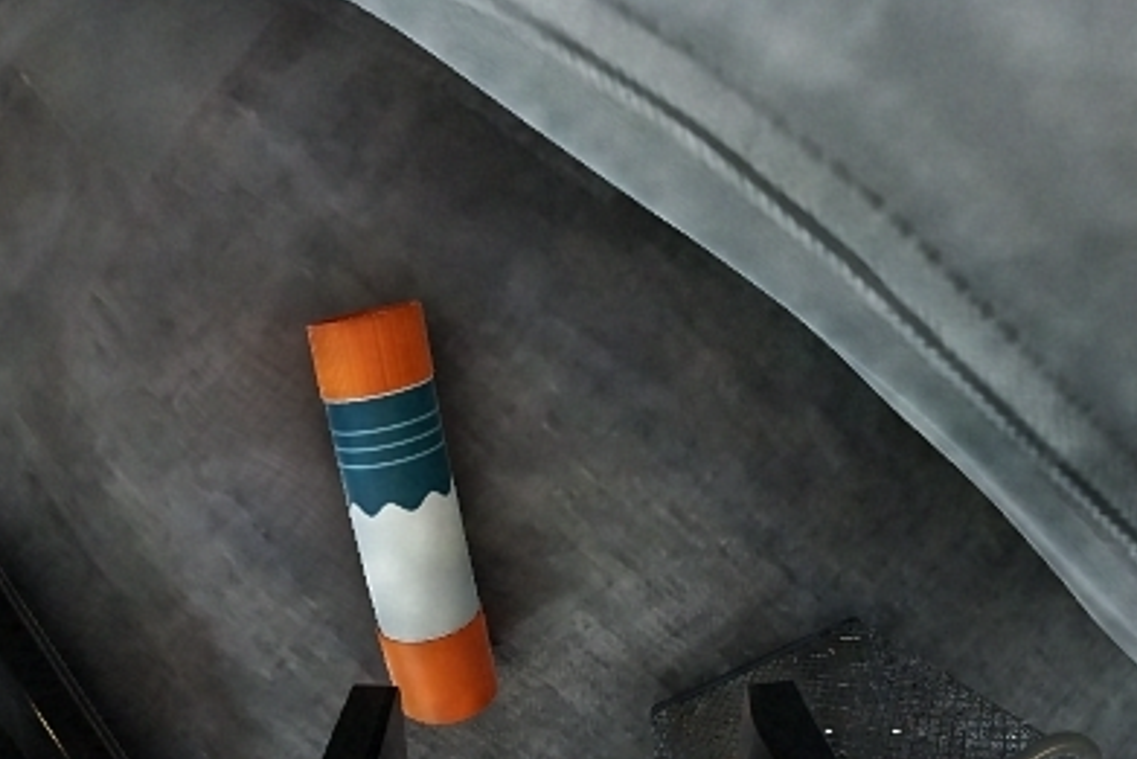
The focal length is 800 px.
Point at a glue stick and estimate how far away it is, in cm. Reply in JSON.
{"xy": [376, 437], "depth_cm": 17.5}
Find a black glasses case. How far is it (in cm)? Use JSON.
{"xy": [47, 737], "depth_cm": 18.2}
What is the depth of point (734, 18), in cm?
8.1
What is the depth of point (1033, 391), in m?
0.09
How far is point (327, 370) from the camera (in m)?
0.17
